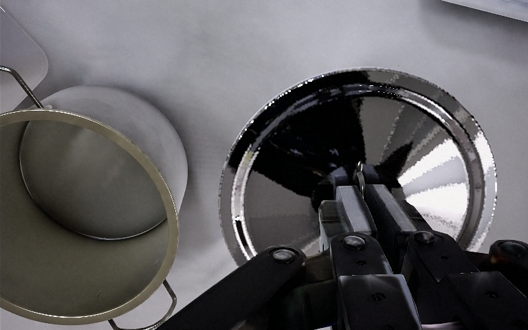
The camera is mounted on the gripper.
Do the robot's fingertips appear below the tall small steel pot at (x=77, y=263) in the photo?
No.

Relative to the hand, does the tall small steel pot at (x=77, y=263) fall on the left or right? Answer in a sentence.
From the hand's current position, the tall small steel pot at (x=77, y=263) is to the left.

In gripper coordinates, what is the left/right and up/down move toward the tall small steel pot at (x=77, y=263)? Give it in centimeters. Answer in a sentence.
The in-plane displacement from the gripper axis to the tall small steel pot at (x=77, y=263) amounts to 13.0 cm to the left and 6.0 cm down.

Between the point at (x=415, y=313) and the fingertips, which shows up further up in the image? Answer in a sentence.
In the image, the fingertips appear further up.

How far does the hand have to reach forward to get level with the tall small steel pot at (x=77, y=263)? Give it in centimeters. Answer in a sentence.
The gripper's remaining advance to be level with the tall small steel pot at (x=77, y=263) is 6.1 cm.

